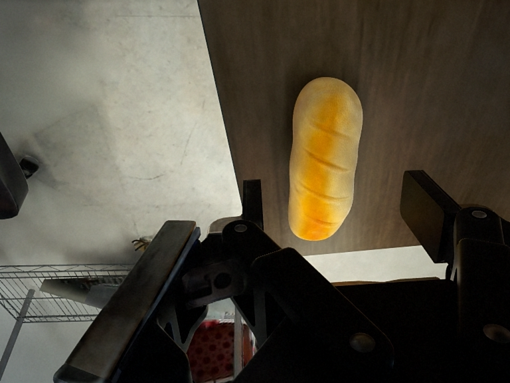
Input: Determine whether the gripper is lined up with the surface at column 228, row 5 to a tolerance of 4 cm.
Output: No
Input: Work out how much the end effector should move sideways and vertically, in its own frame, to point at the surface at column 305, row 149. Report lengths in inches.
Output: Go 0.4 in left and 0.7 in up.
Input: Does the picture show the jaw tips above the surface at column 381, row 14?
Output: No.
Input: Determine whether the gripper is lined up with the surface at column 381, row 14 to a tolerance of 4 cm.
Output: No
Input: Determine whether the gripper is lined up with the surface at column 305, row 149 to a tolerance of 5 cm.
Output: Yes
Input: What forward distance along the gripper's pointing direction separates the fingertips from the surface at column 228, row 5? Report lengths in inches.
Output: Roughly 0.2 in ahead of the tips.
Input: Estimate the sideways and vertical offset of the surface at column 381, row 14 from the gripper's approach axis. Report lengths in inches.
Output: It's 0.6 in right and 2.7 in up.
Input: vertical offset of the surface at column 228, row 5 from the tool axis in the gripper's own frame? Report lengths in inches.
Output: It's 2.9 in up.
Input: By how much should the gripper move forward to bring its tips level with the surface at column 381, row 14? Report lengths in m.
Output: That'd be 0.008 m.
